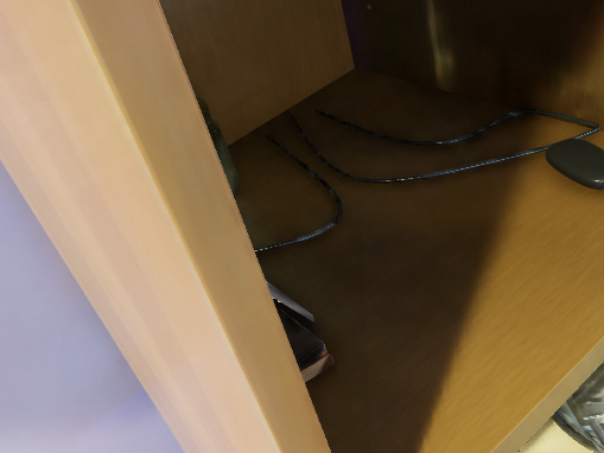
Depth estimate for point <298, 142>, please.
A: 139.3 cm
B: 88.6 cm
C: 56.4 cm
C
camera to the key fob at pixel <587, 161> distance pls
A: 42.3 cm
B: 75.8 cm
A
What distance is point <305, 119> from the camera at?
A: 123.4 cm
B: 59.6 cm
B
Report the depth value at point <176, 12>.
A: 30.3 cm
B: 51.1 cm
B
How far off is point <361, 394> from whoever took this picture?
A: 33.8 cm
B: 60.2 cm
A
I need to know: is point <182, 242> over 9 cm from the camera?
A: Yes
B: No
A
